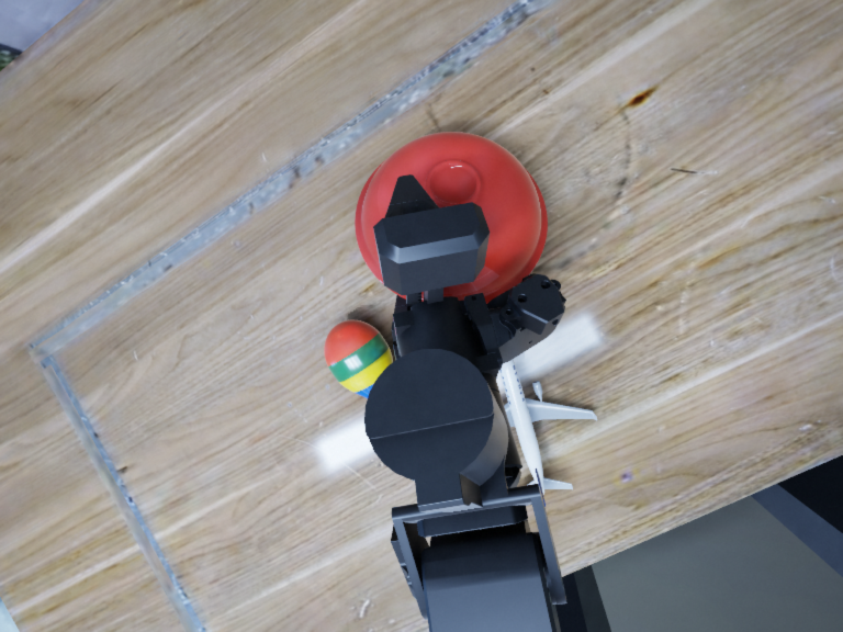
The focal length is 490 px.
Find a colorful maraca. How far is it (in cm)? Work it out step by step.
Position in the image: (356, 360)
Edges: (337, 380), (374, 328)
Size in the image = sqrt((374 - 337)^2 + (380 - 328)^2) = 64 px
True size: about 5.8 cm
Depth = focal length * true size / size in the image = 490 * 5.8 / 64 = 44.4 cm
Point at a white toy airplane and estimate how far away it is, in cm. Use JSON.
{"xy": [518, 410], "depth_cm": 43.6}
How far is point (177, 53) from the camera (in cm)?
48.7
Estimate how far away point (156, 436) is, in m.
0.53
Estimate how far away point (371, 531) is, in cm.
49.4
